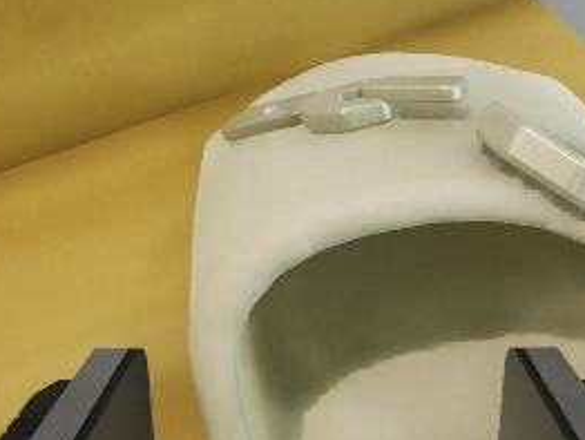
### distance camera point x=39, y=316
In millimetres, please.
Point x=39, y=316 sits about 223 millimetres away.

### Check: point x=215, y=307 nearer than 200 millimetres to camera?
yes

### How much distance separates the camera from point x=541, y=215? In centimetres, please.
Its depth is about 11.4 centimetres.

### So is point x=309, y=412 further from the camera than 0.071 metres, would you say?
yes

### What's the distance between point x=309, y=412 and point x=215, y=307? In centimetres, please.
Around 4.6 centimetres, point to point.

